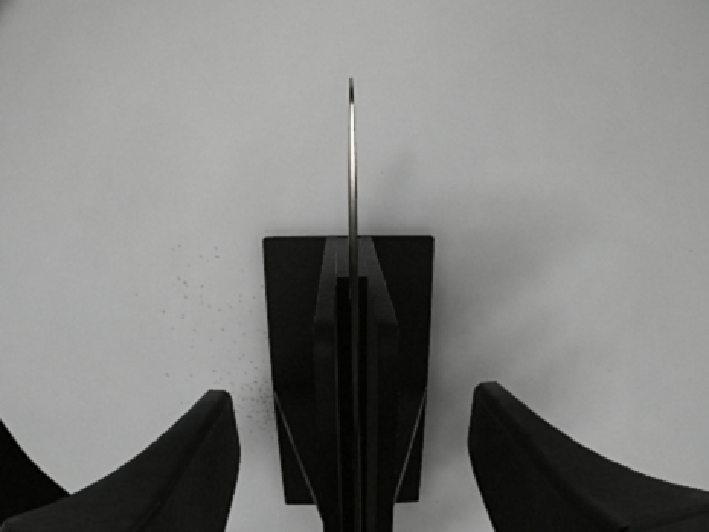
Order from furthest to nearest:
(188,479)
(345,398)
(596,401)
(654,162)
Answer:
(596,401) > (654,162) > (345,398) > (188,479)

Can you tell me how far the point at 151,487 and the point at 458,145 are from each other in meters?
0.193

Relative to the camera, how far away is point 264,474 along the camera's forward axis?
0.260 meters

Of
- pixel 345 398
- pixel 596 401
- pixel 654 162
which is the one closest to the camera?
pixel 345 398

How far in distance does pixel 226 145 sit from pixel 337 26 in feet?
0.245

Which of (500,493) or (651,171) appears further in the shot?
(651,171)

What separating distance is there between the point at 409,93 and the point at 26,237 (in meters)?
0.211

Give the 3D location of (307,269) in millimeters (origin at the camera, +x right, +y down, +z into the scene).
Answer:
(-22, 1, 226)

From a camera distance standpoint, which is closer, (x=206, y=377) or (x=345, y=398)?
(x=345, y=398)

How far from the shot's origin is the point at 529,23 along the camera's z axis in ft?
0.669

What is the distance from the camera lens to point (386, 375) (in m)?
0.112

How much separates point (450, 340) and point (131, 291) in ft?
0.543

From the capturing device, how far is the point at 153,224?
0.732 ft

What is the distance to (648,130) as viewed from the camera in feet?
0.712

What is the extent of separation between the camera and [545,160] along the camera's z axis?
8.69 inches

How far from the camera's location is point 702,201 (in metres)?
0.227

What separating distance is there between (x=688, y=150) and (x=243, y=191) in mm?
237

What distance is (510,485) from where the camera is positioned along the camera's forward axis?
9.1 cm

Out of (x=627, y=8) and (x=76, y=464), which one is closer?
(x=627, y=8)

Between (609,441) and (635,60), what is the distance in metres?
0.225

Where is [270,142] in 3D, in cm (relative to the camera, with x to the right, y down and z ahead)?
(-3.8, -5.7, 21.6)

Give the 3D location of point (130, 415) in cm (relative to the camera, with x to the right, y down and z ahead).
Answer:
(-12.9, 8.4, 24.8)

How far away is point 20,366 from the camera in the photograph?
240 millimetres
